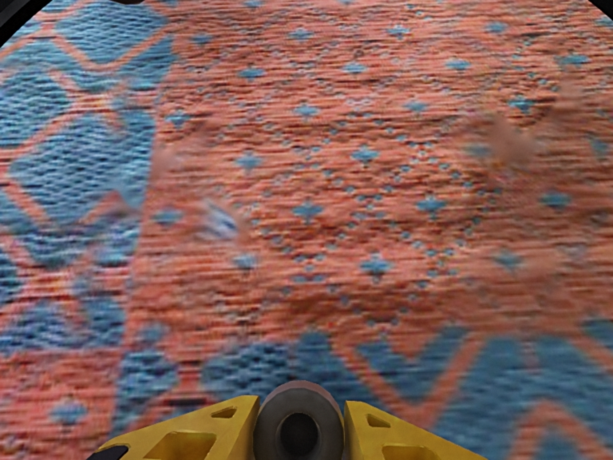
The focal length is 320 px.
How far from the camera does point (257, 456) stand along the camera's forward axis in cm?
7.7

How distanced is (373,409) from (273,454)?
0.027 metres

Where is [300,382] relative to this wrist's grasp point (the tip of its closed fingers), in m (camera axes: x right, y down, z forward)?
(0.000, -0.008, 0.001)

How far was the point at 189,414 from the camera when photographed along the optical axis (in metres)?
0.076

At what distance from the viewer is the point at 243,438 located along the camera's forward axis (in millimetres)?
73

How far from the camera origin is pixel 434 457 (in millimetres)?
64

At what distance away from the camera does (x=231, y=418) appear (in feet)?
0.244

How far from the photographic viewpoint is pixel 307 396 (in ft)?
0.269

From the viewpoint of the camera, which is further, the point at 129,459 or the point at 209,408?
the point at 209,408

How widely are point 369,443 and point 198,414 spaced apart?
0.040 metres

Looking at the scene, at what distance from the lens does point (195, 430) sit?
0.226 feet

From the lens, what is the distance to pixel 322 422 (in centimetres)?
8.0

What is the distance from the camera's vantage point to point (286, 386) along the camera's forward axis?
0.288 feet

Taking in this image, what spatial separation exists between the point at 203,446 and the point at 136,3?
0.536ft

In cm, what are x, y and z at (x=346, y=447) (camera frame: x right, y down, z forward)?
(1.1, 5.8, 8.5)

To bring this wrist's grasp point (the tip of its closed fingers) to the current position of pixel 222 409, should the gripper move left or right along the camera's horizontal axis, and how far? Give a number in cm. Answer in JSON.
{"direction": "left", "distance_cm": 1.9}

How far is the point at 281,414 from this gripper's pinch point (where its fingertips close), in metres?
0.012

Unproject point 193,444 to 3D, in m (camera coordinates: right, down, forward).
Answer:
(-0.025, 0.047, 0.070)

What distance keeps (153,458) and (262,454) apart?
0.027 metres

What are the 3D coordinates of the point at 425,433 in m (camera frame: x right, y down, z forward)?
(0.027, 0.045, 0.071)

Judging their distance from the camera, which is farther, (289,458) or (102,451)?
(289,458)

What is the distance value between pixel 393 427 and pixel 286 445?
31mm

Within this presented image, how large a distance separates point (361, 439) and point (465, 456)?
0.067 ft

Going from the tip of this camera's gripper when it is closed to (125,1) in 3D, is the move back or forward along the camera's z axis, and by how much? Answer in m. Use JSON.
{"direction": "forward", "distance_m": 0.038}
